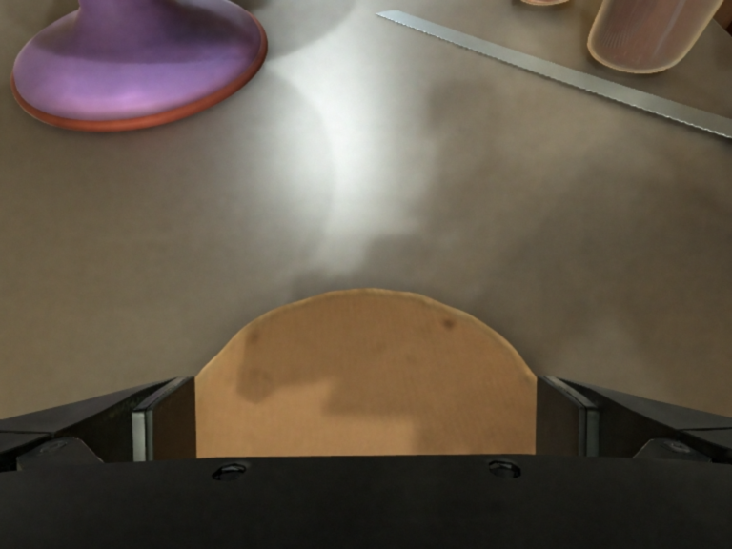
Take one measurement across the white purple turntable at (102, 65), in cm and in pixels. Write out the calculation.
Actual size ≈ 19.7 cm
Endpoints: (14, 65), (262, 65)
Apparent size = 262 − 14 = 248 px
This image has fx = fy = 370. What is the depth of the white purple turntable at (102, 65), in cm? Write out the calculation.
Depth = focal length × actual size ÷ apparent size = 370 × 19.7 ÷ 248 = 29.4 cm
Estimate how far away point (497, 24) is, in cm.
36.2
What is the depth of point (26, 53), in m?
0.303
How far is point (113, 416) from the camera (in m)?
0.077
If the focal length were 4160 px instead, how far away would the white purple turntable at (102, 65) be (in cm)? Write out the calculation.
Depth = focal length × actual size ÷ apparent size = 4160 × 19.7 ÷ 248 = 330.5 cm
